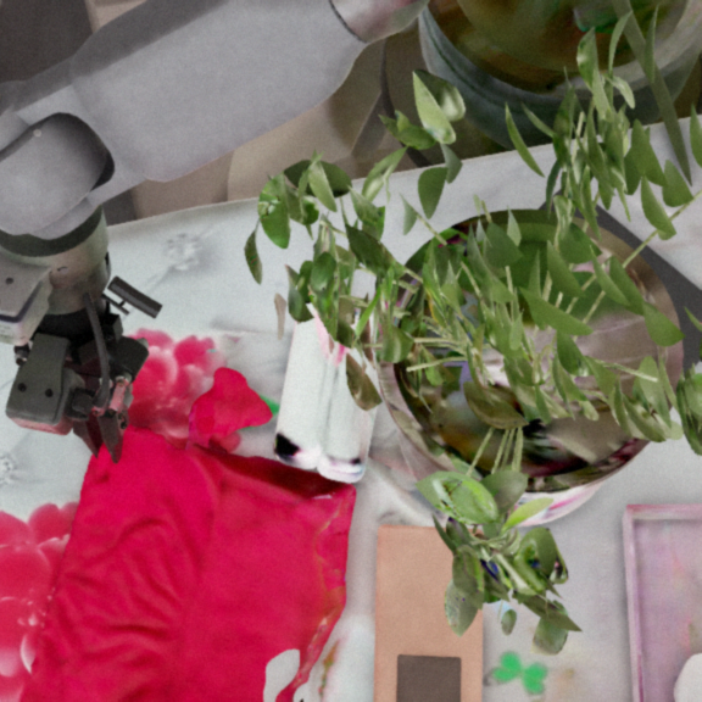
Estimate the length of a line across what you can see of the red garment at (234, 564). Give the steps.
Actual size ~ 20.1 cm
Edge pixels: (73, 520), (345, 596)
Apparent size = sqrt((345 - 73)**2 + (596 - 520)**2) = 282 px
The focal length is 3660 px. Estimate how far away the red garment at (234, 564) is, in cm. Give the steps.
Depth = focal length * actual size / apparent size = 3660 * 20.1 / 282 = 260.9 cm
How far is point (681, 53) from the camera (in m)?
2.998
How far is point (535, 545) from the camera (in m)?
2.390
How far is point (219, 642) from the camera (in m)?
2.603
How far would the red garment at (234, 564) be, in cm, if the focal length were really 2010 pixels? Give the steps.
Depth = focal length * actual size / apparent size = 2010 * 20.1 / 282 = 143.3 cm
